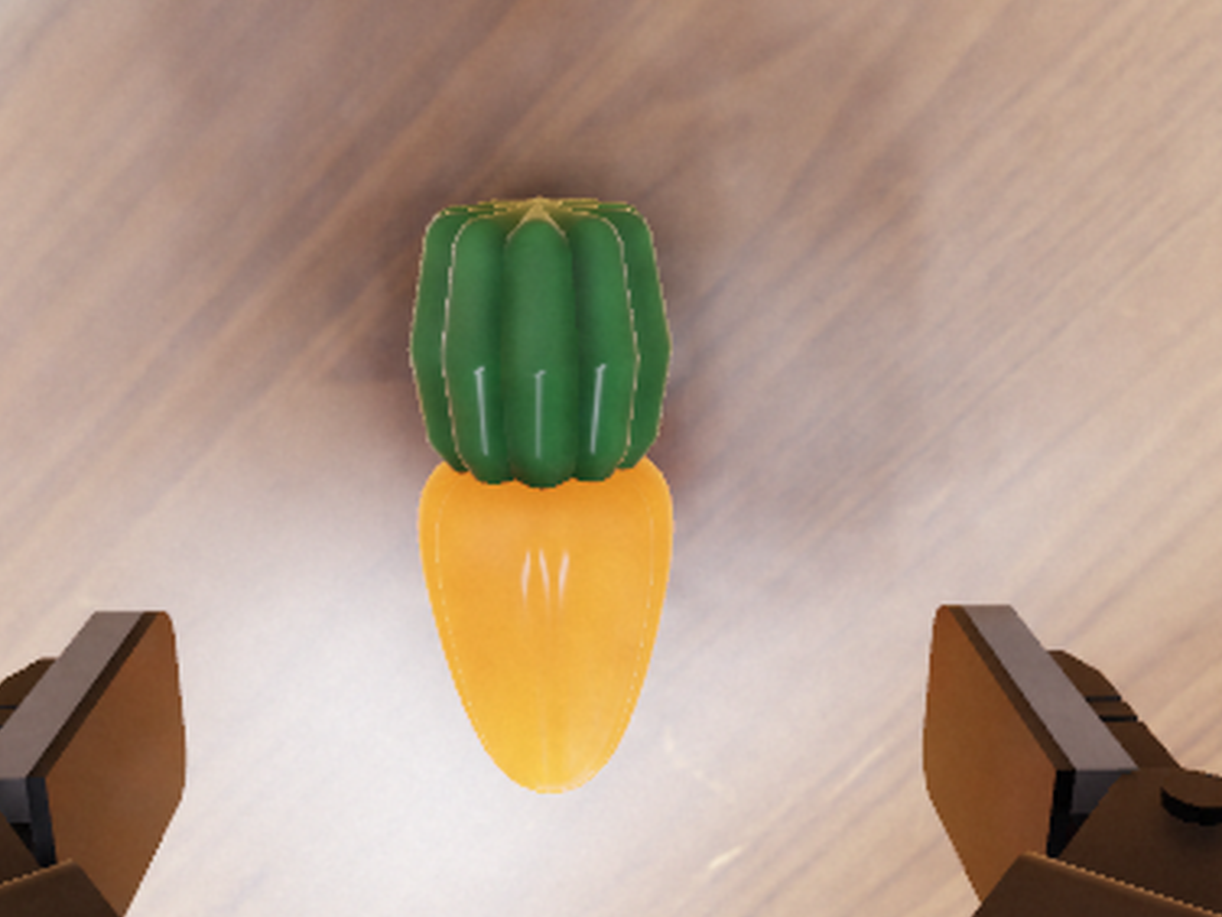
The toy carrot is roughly 3.7 cm across.
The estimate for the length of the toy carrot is 9.1 cm.
